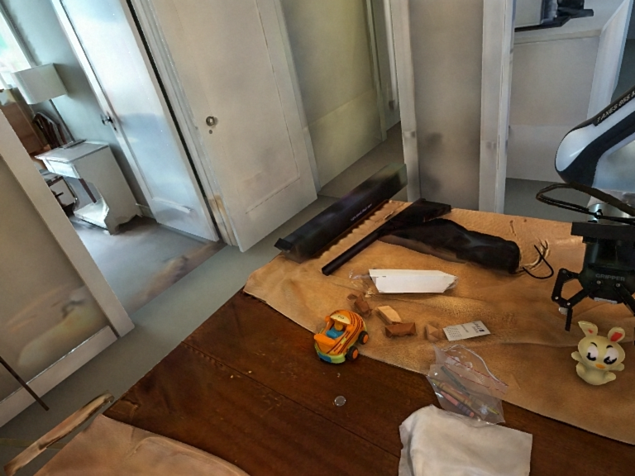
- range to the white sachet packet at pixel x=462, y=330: 32 in
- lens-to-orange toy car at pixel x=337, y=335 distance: 33 in
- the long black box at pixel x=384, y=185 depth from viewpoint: 52 in
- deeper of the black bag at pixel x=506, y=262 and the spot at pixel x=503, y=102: the spot at pixel x=503, y=102
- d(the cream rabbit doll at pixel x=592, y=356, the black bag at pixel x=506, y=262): 12 in
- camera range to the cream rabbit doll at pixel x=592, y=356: 25 in
